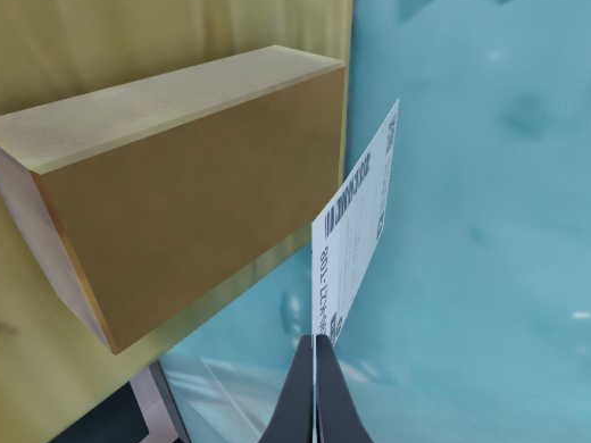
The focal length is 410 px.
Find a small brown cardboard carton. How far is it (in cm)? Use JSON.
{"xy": [150, 189], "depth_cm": 14.3}
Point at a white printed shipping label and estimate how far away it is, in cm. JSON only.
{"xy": [350, 248], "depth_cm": 15.5}
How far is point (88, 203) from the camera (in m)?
0.13
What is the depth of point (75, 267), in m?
0.14
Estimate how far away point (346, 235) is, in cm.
14.2
